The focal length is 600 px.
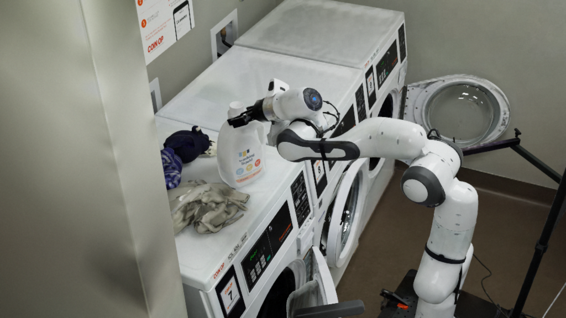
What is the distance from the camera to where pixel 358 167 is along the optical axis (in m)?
2.671

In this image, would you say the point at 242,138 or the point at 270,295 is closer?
the point at 242,138

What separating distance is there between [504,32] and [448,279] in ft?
6.470

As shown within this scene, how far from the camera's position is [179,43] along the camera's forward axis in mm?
2720

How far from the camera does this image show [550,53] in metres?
3.131

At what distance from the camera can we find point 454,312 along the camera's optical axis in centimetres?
180.5

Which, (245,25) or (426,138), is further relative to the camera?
(245,25)

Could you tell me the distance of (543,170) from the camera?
208.4 cm

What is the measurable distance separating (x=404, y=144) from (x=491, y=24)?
1945 mm

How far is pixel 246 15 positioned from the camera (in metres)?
3.308

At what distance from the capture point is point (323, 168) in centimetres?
237.2

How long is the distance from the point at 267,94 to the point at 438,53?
1893 mm

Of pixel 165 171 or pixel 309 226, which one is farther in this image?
pixel 309 226

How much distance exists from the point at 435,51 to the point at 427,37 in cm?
9.7

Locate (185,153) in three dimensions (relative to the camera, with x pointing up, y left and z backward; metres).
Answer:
(0.020, 0.341, -2.094)

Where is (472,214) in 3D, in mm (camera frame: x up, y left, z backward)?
(-143, -489, -1547)

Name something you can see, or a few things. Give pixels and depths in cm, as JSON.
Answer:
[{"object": "beige cloth", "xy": [182, 210], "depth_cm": 183.1}]

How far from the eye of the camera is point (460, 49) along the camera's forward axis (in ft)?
10.905
